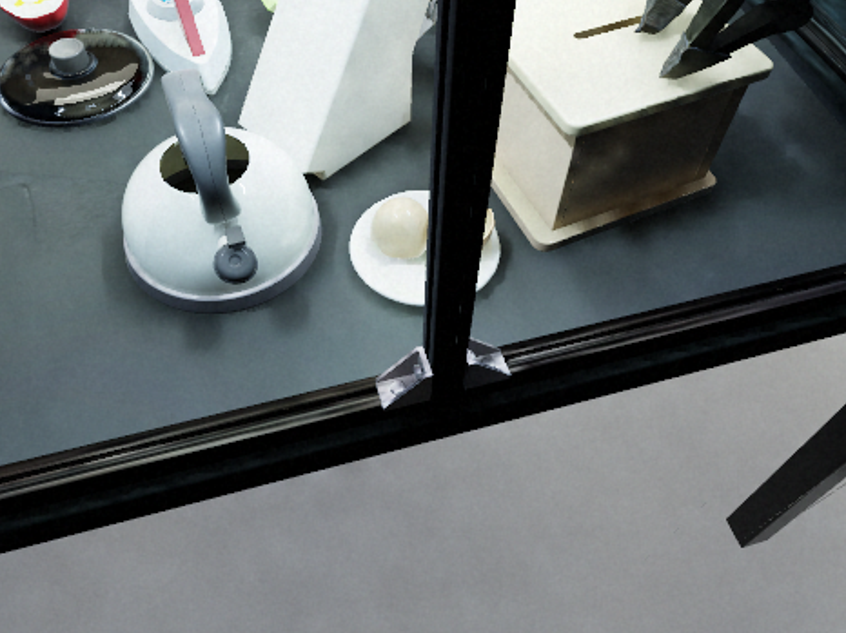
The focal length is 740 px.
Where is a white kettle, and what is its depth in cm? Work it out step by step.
Position in the image: (206, 216)
Edge pixels: (134, 172), (321, 232)
Size in the image = √((321 - 134)² + (232 - 172)²) = 196 px
Physical size ≈ 12.0 cm
Depth = focal length × physical size / size in the image = 740 × 12.0 / 196 = 45.3 cm
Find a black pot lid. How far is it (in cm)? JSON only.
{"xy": [49, 80], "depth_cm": 57.2}
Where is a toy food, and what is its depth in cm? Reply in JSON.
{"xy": [42, 15], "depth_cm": 60.5}
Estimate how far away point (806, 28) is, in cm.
66.5
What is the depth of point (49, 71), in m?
0.578
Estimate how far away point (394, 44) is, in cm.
50.5
